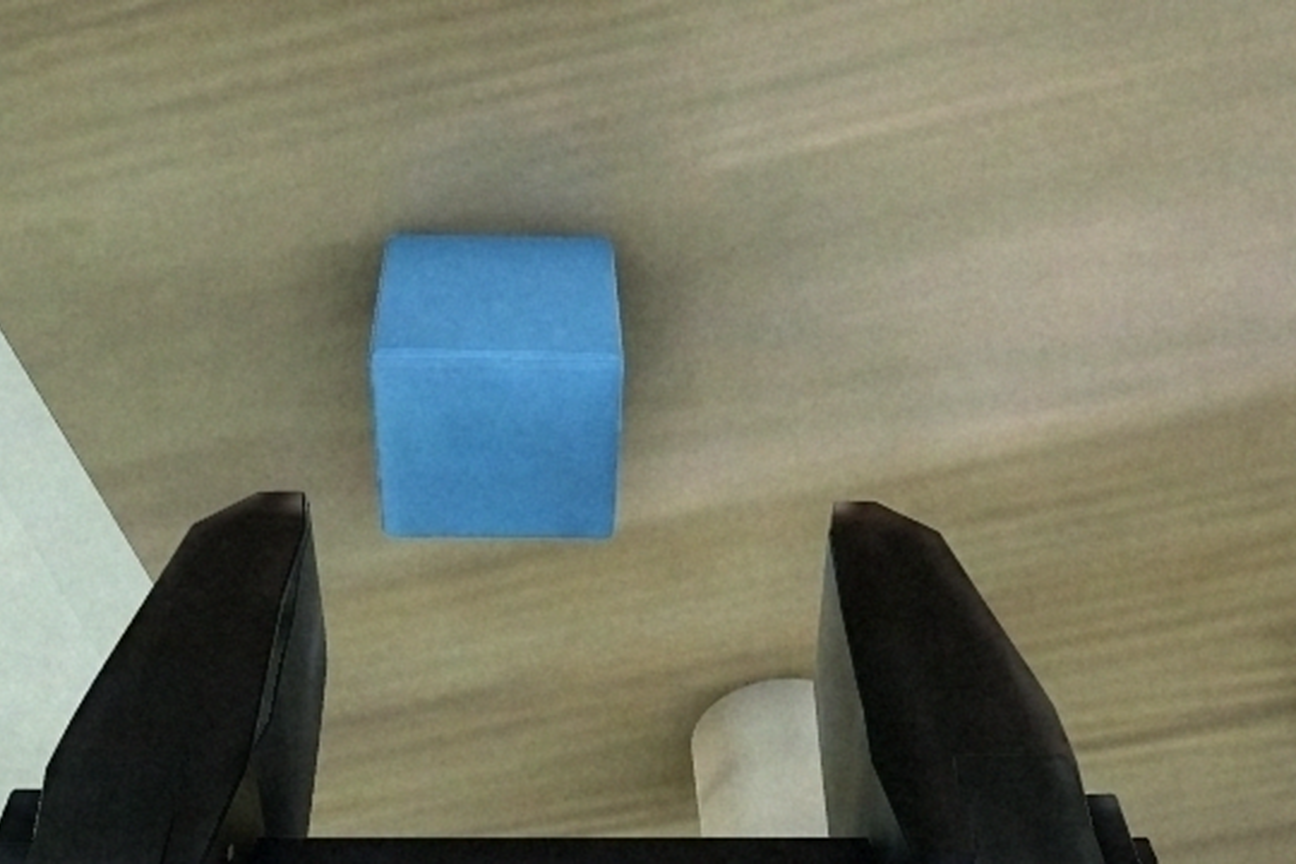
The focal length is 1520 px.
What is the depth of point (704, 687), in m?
0.25
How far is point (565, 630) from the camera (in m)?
0.24
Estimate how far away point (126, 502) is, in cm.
22.3
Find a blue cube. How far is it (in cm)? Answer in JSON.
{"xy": [510, 402], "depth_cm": 17.8}
